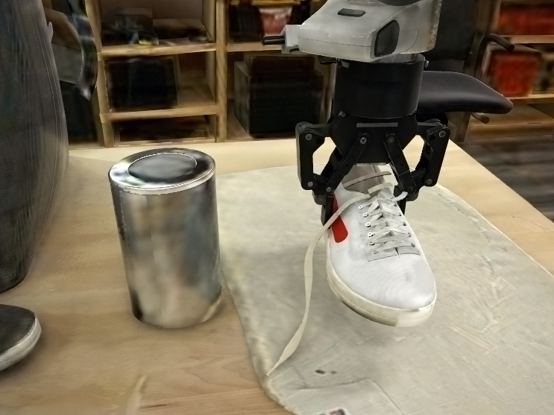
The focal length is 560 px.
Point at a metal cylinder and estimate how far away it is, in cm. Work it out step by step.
Position in the image: (159, 177)
Opposite edges: (108, 177), (215, 165)
Size in the image = sqrt((215 - 108)^2 + (177 - 165)^2) = 108 px
Real size: about 9.5 cm
Distance from the camera = focal length * real size / size in the image = 560 * 9.5 / 108 = 49.3 cm
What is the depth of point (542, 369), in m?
0.514
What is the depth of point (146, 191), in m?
0.477
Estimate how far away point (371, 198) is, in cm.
53.9
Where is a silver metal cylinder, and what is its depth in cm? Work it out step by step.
Position in the image: (171, 253)
Opposite edges: (122, 259), (219, 246)
Size in the image = sqrt((219 - 122)^2 + (259 - 246)^2) = 98 px
Real size: about 9.3 cm
Distance from the camera = focal length * real size / size in the image = 560 * 9.3 / 98 = 53.1 cm
